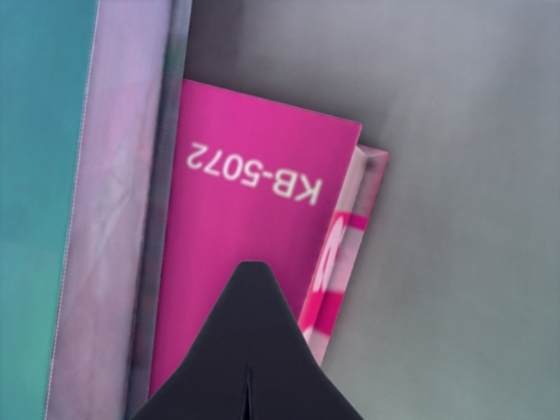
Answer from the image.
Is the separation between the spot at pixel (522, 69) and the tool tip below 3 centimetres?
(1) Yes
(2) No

(2) No

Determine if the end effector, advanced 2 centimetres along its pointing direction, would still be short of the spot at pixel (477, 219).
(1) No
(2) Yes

(2) Yes

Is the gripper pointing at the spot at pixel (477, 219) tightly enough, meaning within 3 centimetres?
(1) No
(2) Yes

(1) No

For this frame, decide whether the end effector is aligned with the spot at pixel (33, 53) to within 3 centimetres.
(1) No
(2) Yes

(1) No

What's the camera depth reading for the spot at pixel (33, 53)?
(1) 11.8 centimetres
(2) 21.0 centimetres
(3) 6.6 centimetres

(1) 11.8 centimetres

